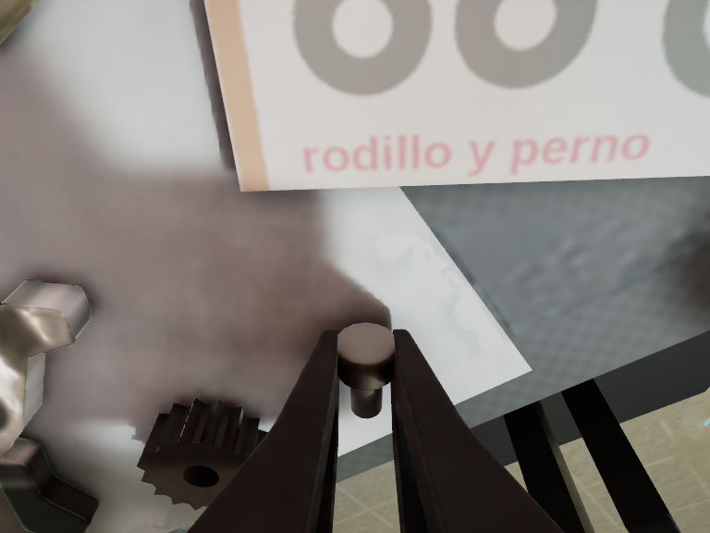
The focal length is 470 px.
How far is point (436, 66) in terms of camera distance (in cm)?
7.1

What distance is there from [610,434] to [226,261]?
676 mm

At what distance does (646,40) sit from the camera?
0.069 meters

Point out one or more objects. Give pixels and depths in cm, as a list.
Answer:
- metal pin (370, 366): 9.2 cm

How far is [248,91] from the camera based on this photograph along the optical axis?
0.240 ft

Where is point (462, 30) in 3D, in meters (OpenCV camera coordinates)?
(0.016, -0.034, 0.068)

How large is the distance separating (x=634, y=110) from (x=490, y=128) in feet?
0.074

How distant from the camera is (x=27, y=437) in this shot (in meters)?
0.131

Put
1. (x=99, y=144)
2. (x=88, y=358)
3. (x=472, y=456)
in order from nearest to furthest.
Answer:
(x=472, y=456)
(x=99, y=144)
(x=88, y=358)

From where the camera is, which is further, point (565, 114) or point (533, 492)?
point (533, 492)

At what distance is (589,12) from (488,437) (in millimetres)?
1038

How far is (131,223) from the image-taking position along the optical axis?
0.310ft

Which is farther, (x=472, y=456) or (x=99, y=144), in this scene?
(x=99, y=144)

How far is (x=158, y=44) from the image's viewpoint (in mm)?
77

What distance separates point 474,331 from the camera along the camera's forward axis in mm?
110

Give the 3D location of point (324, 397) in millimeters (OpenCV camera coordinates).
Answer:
(-5, 21, 77)

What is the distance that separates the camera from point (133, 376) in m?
0.118
